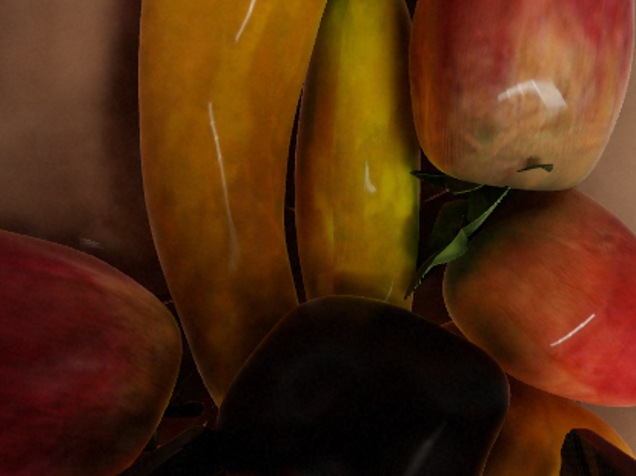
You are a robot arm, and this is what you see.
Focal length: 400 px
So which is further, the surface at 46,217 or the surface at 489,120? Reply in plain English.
The surface at 46,217 is the more distant one.

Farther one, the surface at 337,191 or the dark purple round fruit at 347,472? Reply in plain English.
It's the surface at 337,191.

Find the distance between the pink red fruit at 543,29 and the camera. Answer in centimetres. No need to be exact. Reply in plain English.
Approximately 7 centimeters.

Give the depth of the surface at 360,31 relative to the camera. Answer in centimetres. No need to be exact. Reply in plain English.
Maybe 10 centimeters.

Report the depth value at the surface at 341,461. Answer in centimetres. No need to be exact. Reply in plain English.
6 centimeters, roughly.

